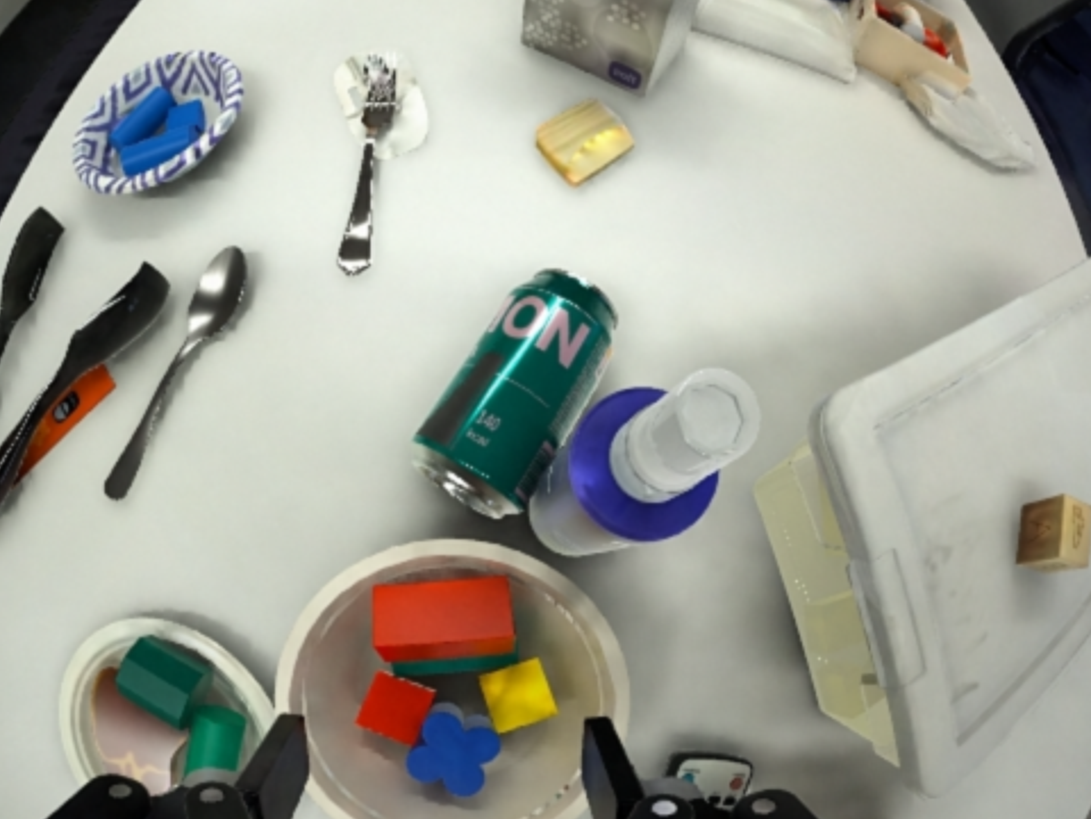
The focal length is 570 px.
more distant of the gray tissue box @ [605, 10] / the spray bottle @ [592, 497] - The gray tissue box
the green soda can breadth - 0.062 meters
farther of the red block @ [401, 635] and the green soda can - The green soda can
